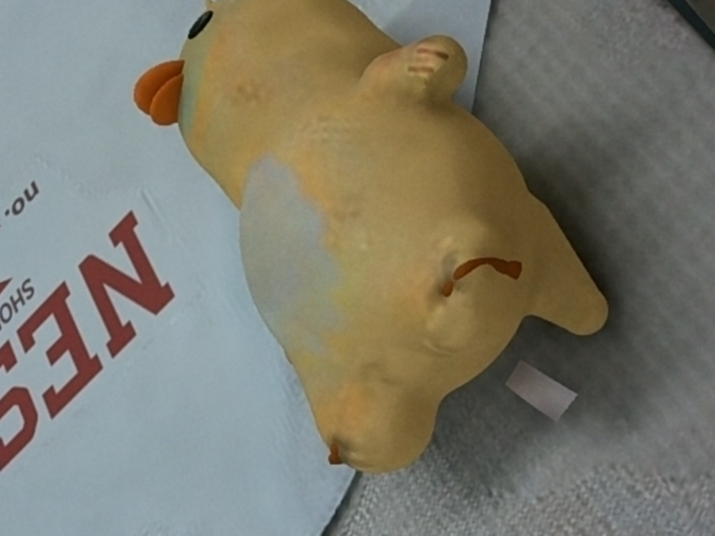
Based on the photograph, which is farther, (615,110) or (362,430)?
(615,110)

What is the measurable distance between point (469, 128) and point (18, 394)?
12.65 inches

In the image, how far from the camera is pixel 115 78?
2.109 ft

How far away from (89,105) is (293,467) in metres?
0.25

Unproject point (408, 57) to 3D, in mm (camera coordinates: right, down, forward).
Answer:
(17, -72, 414)

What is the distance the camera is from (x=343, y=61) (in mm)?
454

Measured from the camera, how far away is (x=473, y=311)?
38.7cm

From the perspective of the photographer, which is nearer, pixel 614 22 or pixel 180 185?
pixel 614 22

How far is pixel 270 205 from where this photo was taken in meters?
0.42

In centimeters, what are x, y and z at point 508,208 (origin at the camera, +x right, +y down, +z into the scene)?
(5.0, -2.0, 40.6)

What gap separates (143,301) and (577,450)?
238 mm

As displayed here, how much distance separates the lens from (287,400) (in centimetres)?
52.5

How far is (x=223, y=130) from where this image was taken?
46.4 centimetres

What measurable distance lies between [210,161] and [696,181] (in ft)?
0.60

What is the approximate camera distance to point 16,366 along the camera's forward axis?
0.63 metres

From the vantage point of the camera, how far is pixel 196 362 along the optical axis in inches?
22.14

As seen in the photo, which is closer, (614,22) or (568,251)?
(568,251)

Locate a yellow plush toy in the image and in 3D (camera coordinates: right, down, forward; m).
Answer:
[276,83], at (-0.030, -0.069, 0.453)
